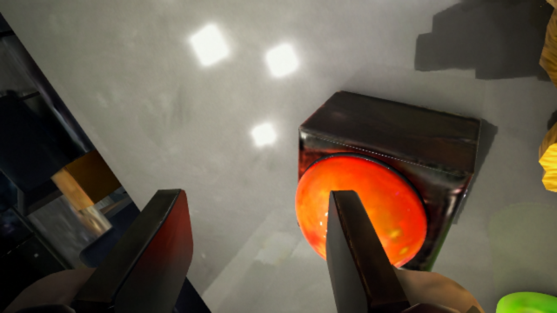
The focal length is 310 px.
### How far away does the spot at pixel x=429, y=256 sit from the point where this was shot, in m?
Approx. 0.211 meters

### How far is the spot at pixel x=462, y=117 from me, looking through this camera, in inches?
Approx. 8.8 inches

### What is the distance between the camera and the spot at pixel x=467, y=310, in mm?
Approx. 49 millimeters

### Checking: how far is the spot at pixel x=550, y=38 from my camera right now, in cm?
Approx. 13.5 centimeters

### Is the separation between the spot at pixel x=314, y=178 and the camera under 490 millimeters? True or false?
True

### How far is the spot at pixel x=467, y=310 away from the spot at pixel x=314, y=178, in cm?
Approx. 15.2 centimeters

